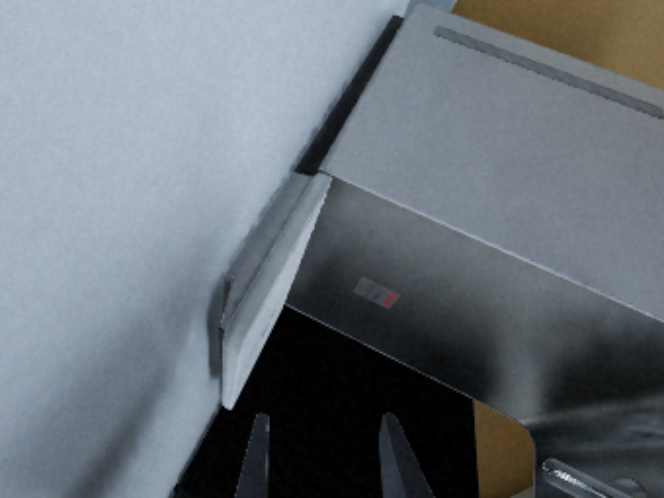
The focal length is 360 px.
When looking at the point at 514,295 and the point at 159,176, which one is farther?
the point at 514,295

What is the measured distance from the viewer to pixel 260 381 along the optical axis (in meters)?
0.456

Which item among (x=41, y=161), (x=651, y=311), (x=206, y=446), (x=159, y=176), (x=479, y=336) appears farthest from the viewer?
(x=206, y=446)

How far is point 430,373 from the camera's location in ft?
1.088

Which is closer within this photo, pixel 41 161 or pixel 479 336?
pixel 41 161

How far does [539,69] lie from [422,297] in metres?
0.205

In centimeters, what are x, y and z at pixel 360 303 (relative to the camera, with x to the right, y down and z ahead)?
(1.6, 3.9, 28.2)

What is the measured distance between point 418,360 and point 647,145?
220 mm

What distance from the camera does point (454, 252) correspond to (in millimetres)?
205

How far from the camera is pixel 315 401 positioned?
1.533 ft

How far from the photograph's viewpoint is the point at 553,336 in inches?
9.16

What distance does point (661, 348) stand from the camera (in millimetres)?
210

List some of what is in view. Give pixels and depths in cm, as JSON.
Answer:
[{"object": "flat rectangular tray", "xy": [256, 266], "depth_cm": 15.7}]

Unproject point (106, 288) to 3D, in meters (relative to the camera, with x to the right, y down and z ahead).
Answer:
(-0.044, 0.007, 0.065)

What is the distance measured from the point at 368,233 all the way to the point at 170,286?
0.136m

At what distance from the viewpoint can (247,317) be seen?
0.454 feet

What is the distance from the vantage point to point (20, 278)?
43mm

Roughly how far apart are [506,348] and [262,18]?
0.249 meters
